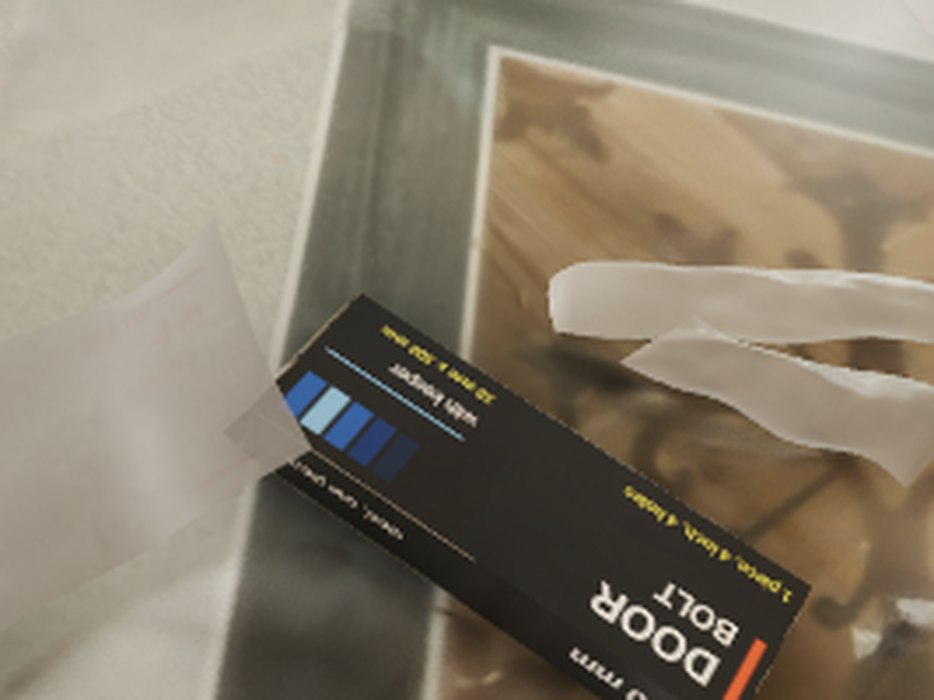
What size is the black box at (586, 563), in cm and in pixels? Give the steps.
Physical size: about 13.4 cm
Endpoints: (287, 364), (762, 681)
Size in the image = sqrt((762 - 287)^2 + (681 - 364)^2) = 571 px
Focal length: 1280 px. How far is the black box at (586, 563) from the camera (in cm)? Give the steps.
Distance = focal length * physical size / size in the image = 1280 * 13.4 / 571 = 30.0 cm
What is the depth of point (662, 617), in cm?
29.6
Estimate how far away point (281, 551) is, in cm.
30.9
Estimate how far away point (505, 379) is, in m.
0.348
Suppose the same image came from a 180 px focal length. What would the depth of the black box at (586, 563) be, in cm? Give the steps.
Distance = focal length * physical size / size in the image = 180 * 13.4 / 571 = 4.2 cm
